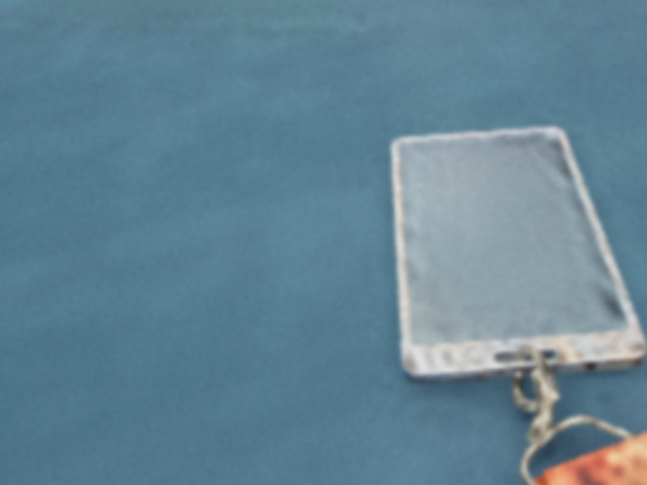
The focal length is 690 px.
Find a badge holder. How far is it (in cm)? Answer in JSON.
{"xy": [509, 241], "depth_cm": 18.3}
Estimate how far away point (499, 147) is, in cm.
21.6
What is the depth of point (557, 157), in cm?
21.0
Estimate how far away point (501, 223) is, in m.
0.189
